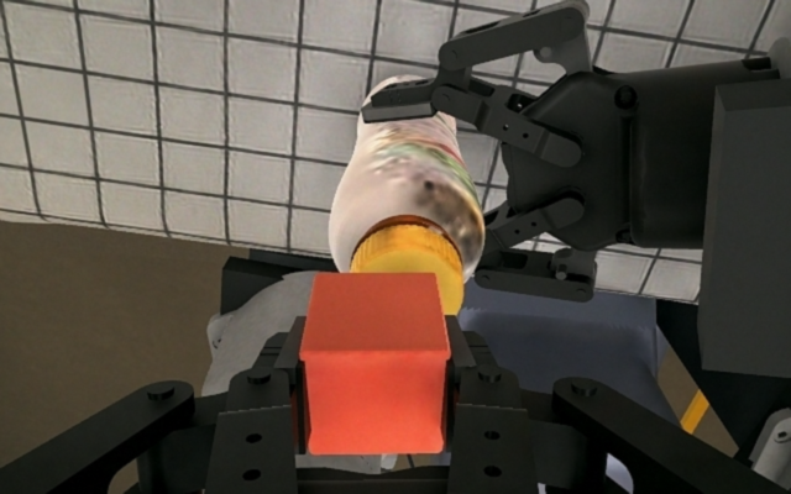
Q1. I'm curious how wide the orange cube at <366, 377> is. I need it in centimetres.
A1. 3.3

Q2. the depth at the orange cube at <366, 377> in centimetres?
A2. 12.5

